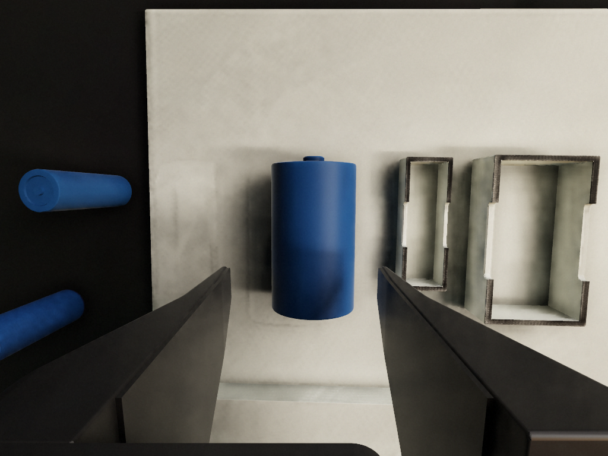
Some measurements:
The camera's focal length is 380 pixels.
[request] What distance is the slender blue cylinder @ (82,187) from the camera at in inches? Return JSON.
[reply] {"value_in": 5.4}
[request] Tell me the distance from the camera to the large blue cylinder @ (300,290). In inches, please. Return JSON.
[reply] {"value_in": 5.4}
[request] Depth estimate for the small blue cylinder @ (53,309), please. In inches, please. Return JSON.
[reply] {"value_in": 6.4}
[request] Say the depth of the spot at (383,317). In inches, please. Return JSON.
[reply] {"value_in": 4.6}
[request] how far away is the spot at (352,0) from the camera in this shot
In inches, please. Return JSON.
[reply] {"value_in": 6.5}
